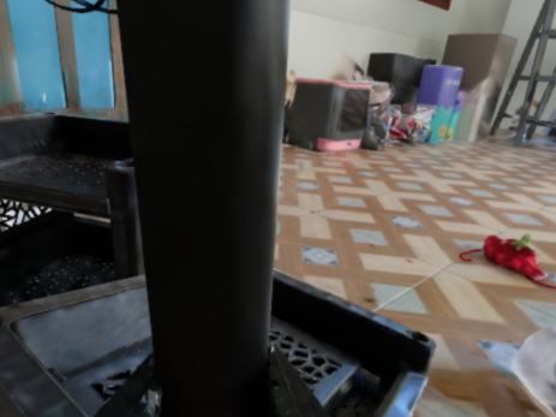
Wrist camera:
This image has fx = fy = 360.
Between the spot at x=189, y=401 and the black patterned plastic panel near x=338, y=385, the more distant from the lens is the black patterned plastic panel near x=338, y=385.
Measured from the camera, the red strawberry toy near x=520, y=251 sits behind the spot at x=29, y=244 by 239 mm.
Between the red strawberry toy near x=520, y=251 and the black patterned plastic panel near x=338, y=385, the distance is 714 mm.
The range from the camera to the spot at x=175, y=349 is 68 mm.
The actual distance between the spot at x=189, y=401 and the spot at x=175, y=349 is close to 15 mm.
In this image, the depth of the spot at x=180, y=274 is roughly 62 mm.
Between the spot at x=57, y=398 and the spot at x=34, y=251, the one lying at greater depth is the spot at x=34, y=251.
